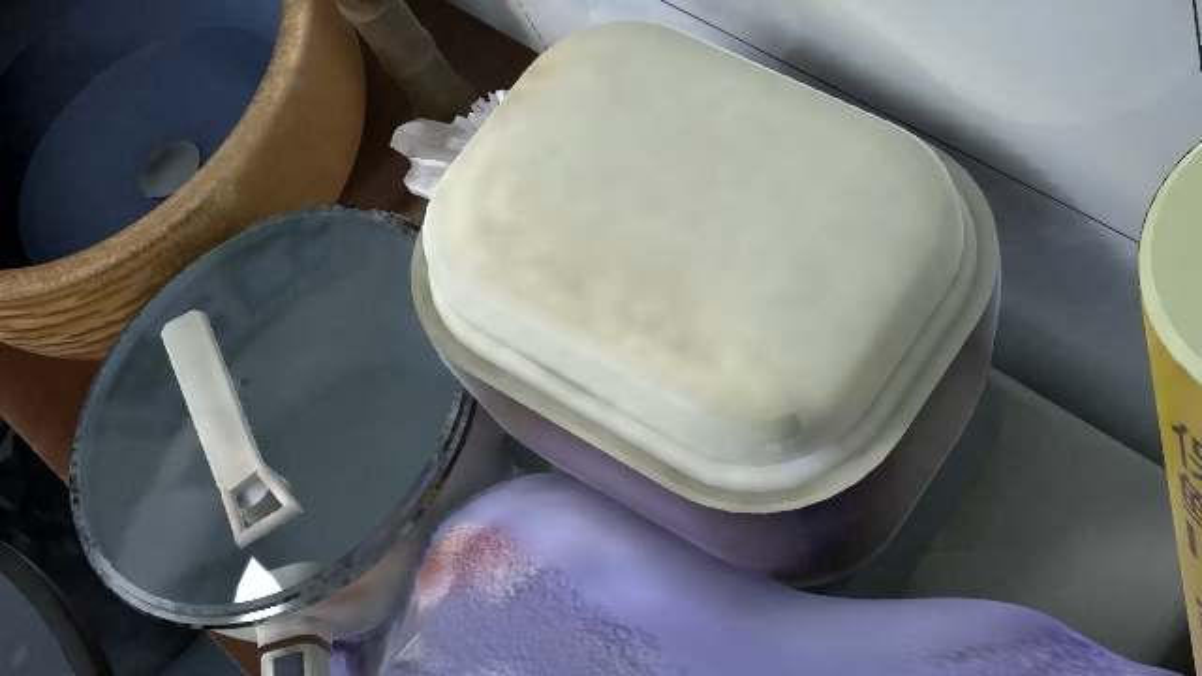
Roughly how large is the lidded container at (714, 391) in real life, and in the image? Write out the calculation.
True size: about 29.9 cm
Edges: (465, 147), (963, 429)
Size in pixels = sqrt((963 - 465)^2 + (429 - 147)^2) = 572 px
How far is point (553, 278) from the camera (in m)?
0.864
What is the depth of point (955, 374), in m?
0.870
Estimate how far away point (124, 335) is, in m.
1.171
